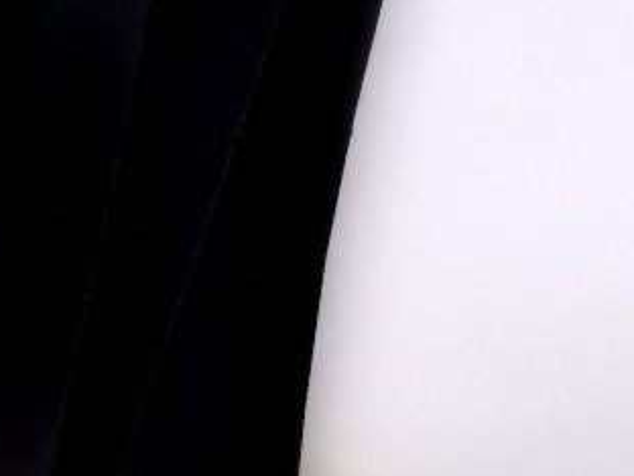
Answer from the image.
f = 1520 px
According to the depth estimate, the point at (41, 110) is 20.9 cm from the camera.
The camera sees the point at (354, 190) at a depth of 23.1 cm.
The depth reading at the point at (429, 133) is 23.2 cm.
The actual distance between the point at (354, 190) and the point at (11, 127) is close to 5.4 cm.
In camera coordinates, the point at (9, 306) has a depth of 20.8 cm.
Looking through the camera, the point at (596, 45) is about 23.4 cm away.
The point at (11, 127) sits 20.8 cm from the camera.
